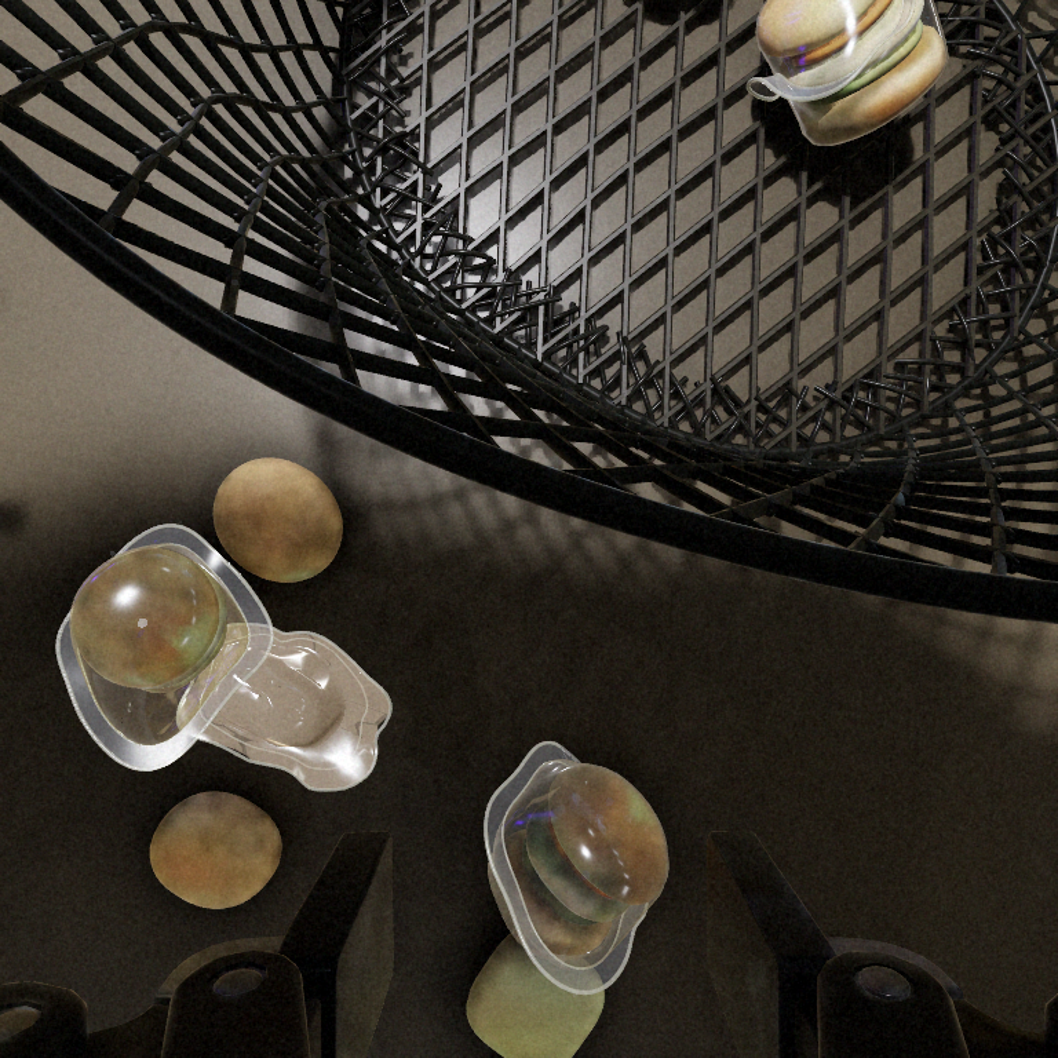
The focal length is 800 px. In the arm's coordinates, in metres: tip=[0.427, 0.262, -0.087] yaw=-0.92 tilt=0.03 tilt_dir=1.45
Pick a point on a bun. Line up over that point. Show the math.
Bun: at (234, 842)
Spot straight below the gripper: (548, 868)
Error right in the picture ≈ -0.059 m
Error up in the picture ≈ -0.003 m
Picture right, in the arm's axes = (cos(yaw), sin(yaw)) = (cos(-0.92), sin(-0.92)) = (0.606, -0.796)
Picture up, in the arm's axes = (-sin(yaw), cos(yaw)) = (0.796, 0.606)
Move = error right × picture right + error up × picture up = -0.059 × (0.606, -0.796) + (-0.003) × (0.796, 0.606) = (-0.038, 0.045) m
Goal = tip + move = (0.427, 0.262) + (-0.038, 0.045) = (0.389, 0.307) m
Distance to move = √((-0.038)² + 0.045²) = 0.059 m
Lined up already (within 0.02 m)? 0.059 ≥ 0.02, so no
